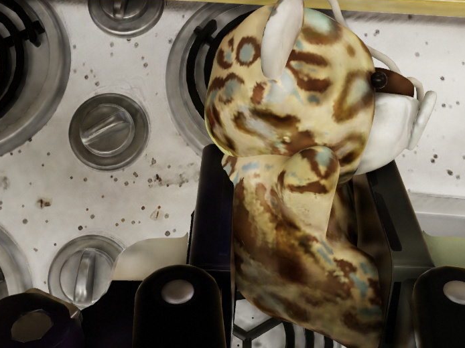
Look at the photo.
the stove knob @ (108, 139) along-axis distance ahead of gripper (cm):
23
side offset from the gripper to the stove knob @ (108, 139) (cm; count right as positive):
-10
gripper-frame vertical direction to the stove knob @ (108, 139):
down
